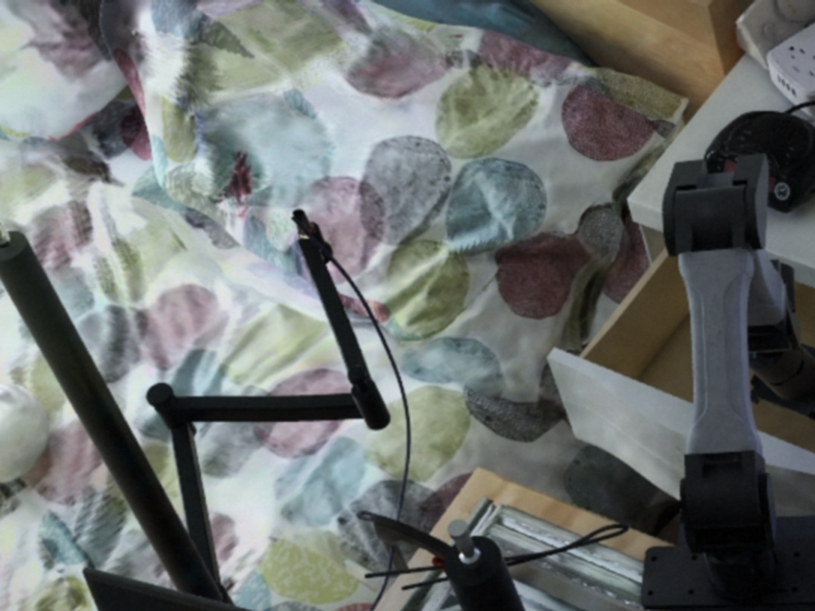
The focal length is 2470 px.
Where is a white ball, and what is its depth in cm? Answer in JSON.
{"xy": [17, 421], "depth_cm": 306.8}
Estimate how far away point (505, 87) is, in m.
3.032
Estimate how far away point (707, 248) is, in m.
2.360
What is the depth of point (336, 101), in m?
3.111
